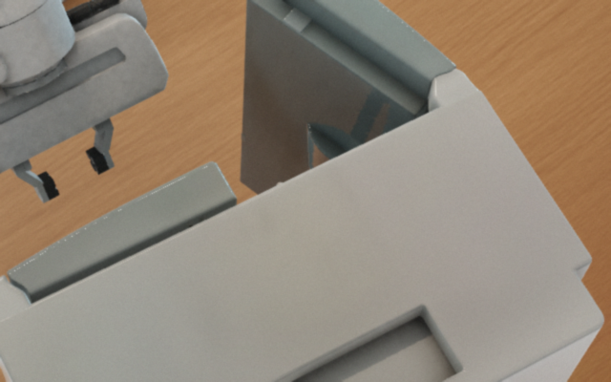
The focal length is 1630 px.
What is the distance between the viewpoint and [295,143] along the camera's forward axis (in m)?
1.350

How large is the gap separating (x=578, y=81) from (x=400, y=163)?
74.0 cm

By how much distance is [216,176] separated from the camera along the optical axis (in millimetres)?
1112

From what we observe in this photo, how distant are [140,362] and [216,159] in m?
0.713

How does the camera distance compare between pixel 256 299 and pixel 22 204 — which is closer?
pixel 256 299

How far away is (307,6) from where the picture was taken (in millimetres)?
1188

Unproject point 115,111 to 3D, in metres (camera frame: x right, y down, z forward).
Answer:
(-0.151, -0.063, 1.294)

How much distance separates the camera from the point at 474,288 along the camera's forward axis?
1087 mm

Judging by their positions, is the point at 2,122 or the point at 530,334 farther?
the point at 2,122

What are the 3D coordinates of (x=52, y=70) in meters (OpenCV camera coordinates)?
(-0.194, -0.092, 1.245)

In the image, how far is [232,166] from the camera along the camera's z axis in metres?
1.750

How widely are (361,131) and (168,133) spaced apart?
54.7 centimetres

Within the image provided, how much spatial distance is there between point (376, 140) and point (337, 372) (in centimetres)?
16.6

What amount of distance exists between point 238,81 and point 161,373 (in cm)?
77.8

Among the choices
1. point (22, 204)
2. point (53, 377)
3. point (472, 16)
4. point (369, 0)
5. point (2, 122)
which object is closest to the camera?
point (53, 377)

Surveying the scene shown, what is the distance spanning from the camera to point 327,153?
1.292 metres

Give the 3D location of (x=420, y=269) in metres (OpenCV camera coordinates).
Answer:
(0.077, 0.053, 1.091)

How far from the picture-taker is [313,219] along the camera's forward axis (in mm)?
1103

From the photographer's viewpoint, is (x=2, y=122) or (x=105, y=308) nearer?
(x=105, y=308)

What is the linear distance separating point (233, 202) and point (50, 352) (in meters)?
0.161

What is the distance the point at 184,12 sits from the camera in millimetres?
1824

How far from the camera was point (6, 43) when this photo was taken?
120.4cm

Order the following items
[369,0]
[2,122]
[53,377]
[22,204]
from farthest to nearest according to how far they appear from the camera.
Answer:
[22,204], [2,122], [369,0], [53,377]
